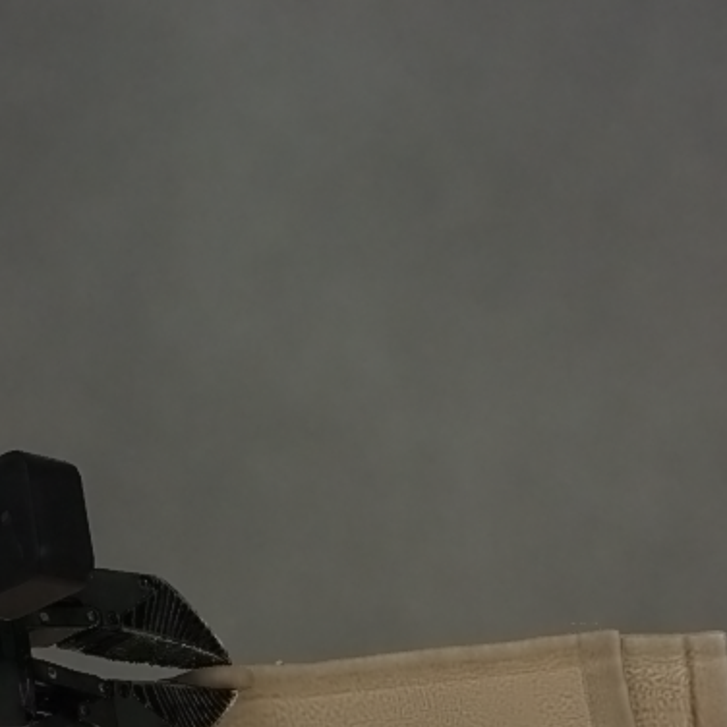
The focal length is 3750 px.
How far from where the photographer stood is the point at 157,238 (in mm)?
2444

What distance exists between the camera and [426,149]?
8.094ft

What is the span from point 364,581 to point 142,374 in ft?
0.647

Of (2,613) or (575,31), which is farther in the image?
(575,31)

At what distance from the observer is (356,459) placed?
2414 millimetres

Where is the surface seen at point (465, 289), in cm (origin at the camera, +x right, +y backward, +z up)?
(6.6, -244.5, 4.9)

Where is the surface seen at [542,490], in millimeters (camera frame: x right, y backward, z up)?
(115, -2414, -82)

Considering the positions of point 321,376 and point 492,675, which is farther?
point 321,376

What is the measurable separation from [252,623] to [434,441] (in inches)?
6.59

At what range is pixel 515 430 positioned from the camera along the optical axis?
2.423 metres

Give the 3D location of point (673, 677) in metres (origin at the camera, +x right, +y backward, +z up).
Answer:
(0.128, -1.538, -0.129)

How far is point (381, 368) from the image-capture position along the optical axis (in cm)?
243.0

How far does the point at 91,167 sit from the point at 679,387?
0.410 meters

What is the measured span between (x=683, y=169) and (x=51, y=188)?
0.416 meters

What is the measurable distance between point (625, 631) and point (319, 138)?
1.252 ft

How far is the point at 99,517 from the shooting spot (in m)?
2.397

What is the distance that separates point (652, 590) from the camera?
7.879 feet

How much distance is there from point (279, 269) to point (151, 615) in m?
0.995

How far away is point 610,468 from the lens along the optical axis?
2.420 metres

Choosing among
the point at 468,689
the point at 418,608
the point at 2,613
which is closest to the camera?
the point at 2,613

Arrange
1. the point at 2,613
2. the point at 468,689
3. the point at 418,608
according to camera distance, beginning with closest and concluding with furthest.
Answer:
the point at 2,613 → the point at 468,689 → the point at 418,608

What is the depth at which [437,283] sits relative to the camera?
2.445 m

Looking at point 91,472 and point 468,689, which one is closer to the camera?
point 468,689
